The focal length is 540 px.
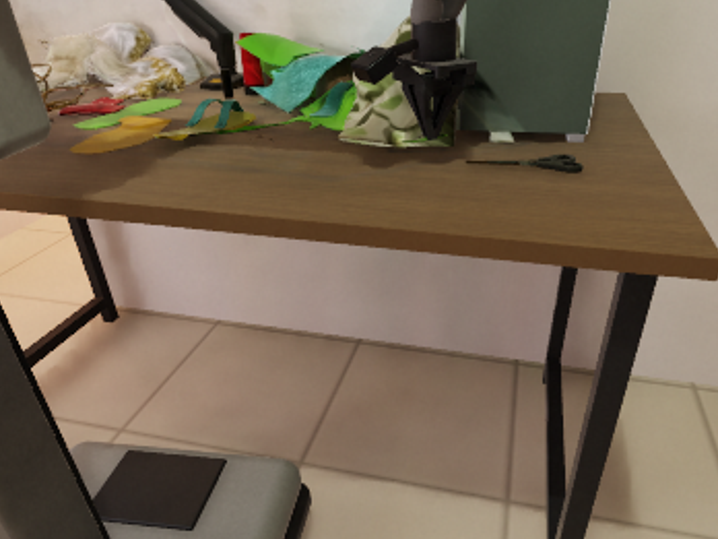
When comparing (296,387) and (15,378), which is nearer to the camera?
(15,378)

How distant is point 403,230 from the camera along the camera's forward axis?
1.902 feet

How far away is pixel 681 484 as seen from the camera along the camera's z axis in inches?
44.47

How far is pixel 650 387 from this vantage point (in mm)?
1402

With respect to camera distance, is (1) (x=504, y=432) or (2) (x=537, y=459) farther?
(1) (x=504, y=432)

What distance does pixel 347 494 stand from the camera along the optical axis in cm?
116.8

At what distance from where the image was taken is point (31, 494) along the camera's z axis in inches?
24.82

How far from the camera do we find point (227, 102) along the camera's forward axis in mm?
960

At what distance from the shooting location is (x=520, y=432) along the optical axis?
1291 millimetres

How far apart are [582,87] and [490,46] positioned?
0.150m

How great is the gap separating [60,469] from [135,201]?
336 millimetres

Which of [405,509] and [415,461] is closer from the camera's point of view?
[405,509]

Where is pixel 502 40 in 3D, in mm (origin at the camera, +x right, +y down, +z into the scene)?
(208, -328, 776)

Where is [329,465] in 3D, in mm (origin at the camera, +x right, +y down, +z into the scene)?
(-67, 454, 1242)

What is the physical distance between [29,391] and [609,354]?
666mm

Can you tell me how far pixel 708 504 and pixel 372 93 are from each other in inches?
42.77

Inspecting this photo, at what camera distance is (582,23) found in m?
0.745
